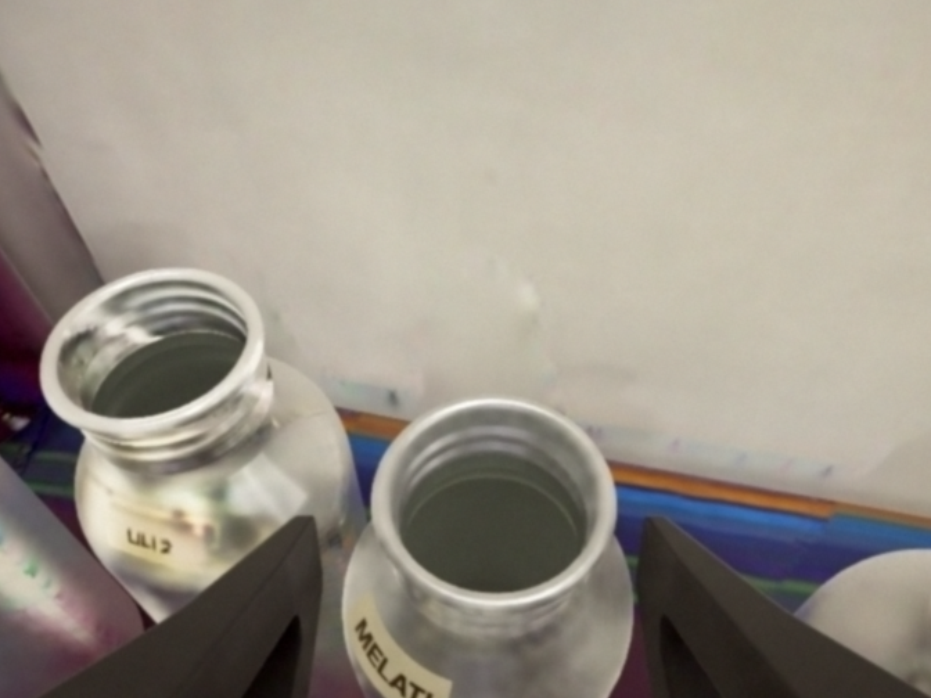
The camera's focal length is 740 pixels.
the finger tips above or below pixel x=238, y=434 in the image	below
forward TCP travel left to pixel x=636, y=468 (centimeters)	13.9
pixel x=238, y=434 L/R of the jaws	left
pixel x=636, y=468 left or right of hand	right
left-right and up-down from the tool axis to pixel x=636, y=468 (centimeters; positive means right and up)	[6.0, -8.9]
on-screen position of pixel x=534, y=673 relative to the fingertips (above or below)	below
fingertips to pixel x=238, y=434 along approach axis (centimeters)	1.6
